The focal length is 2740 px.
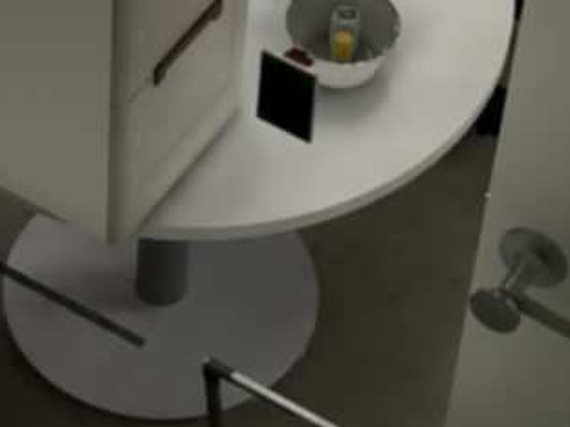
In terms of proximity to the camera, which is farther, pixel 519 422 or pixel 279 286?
pixel 279 286

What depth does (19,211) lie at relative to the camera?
14.465 ft

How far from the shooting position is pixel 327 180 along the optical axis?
353.0 centimetres

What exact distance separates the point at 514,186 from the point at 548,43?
0.246m

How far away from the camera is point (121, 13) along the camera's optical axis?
10.185 ft

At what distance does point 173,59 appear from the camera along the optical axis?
3.284 meters

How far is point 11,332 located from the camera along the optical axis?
424.0 cm

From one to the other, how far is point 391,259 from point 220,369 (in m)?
0.947

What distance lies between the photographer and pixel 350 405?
13.814 ft

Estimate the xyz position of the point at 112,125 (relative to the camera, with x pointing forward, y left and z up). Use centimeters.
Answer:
(326.0, 20.5, 10.5)

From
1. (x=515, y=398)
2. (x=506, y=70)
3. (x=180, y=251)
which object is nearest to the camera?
(x=515, y=398)

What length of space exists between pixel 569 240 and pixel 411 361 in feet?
3.891

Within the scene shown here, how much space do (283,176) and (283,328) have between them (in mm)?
783

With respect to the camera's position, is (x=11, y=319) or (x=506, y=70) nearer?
(x=11, y=319)

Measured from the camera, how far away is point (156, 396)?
4180 mm

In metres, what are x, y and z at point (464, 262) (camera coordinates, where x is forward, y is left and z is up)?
(4.398, -0.289, -0.080)

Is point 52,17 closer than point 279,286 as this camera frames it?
Yes

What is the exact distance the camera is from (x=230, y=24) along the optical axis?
3.425 metres

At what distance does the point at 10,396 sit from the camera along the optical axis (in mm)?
4184

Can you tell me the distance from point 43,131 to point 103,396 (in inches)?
35.90

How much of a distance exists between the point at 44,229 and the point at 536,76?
1578 mm

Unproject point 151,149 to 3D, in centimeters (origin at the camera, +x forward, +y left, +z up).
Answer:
(338.2, 16.5, 7.9)

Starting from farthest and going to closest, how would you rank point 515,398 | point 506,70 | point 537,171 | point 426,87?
point 506,70
point 426,87
point 515,398
point 537,171
